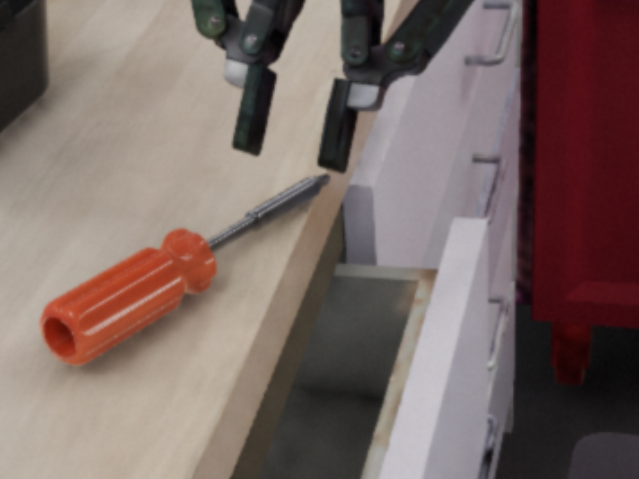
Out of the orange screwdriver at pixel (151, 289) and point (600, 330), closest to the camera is the orange screwdriver at pixel (151, 289).
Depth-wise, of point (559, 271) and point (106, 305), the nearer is point (106, 305).
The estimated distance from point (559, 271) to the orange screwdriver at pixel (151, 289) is 48.6 inches.
